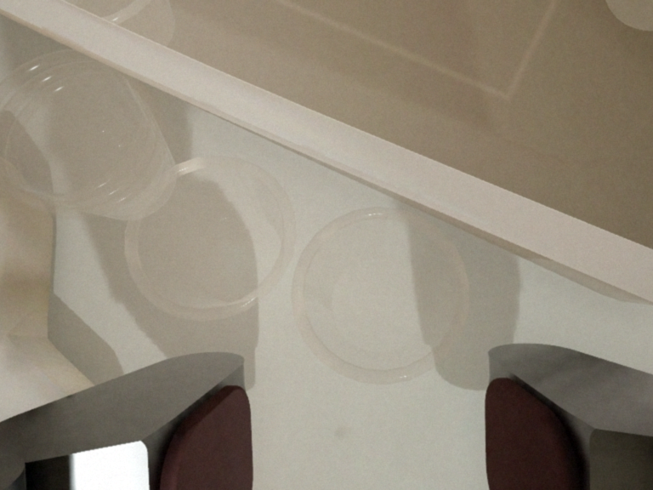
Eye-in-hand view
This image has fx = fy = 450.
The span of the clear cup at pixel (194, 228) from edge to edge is 4.5 centimeters.
